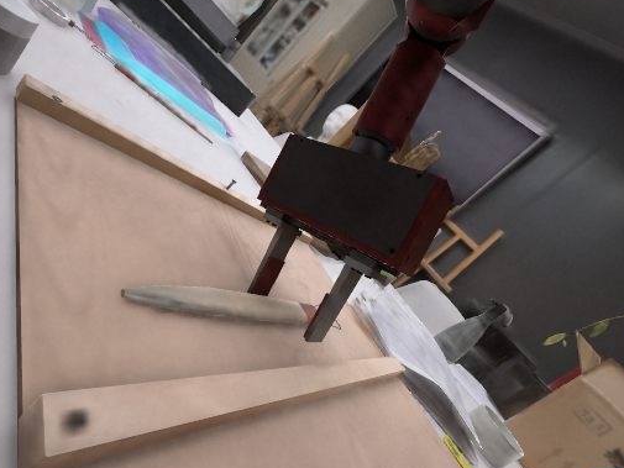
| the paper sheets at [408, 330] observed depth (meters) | 0.66 |
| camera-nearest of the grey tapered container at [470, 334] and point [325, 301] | point [325, 301] |
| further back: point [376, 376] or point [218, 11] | point [218, 11] |
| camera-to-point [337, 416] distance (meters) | 0.27 |
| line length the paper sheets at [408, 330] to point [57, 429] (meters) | 0.64 |
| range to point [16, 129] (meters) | 0.22 |
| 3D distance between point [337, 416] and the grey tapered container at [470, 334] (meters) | 0.74 |
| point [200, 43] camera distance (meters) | 1.00 |
